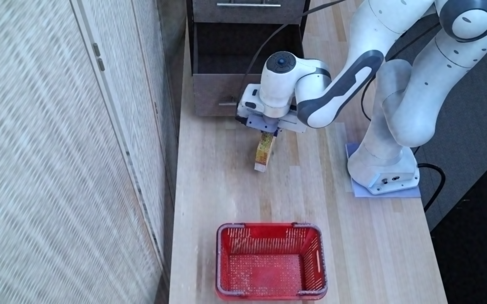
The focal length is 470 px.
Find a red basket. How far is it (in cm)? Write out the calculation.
Pixel: (262, 229)
Edge pixels: (215, 261), (324, 261)
Size in pixels = 324 - 215 = 109 px
Physical size ≈ 27.8 cm
Depth = focal length * physical size / size in pixels = 470 * 27.8 / 109 = 119.9 cm
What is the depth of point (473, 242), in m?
1.56
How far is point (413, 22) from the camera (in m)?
0.98
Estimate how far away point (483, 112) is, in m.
2.67
